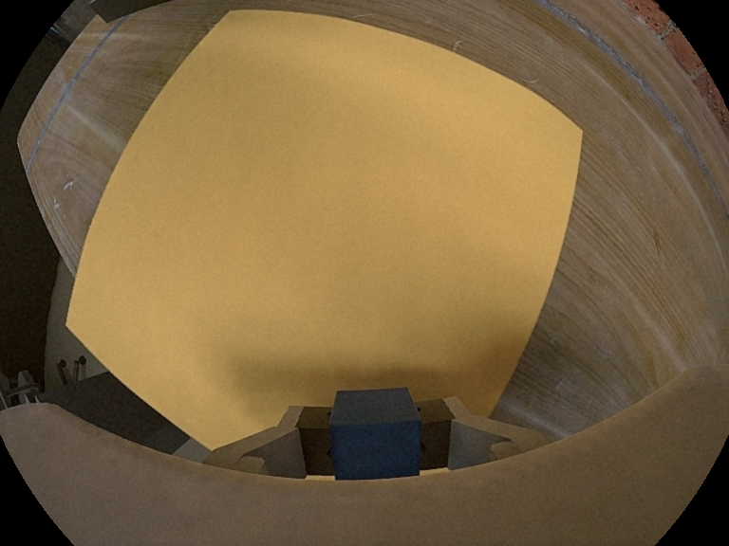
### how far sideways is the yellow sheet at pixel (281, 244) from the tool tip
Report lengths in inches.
left: 1.8 inches

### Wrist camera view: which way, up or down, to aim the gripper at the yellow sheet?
up

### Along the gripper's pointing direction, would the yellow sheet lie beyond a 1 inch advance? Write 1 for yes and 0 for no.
1

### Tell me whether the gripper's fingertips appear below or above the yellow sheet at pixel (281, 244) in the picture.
below

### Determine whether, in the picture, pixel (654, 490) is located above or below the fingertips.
below

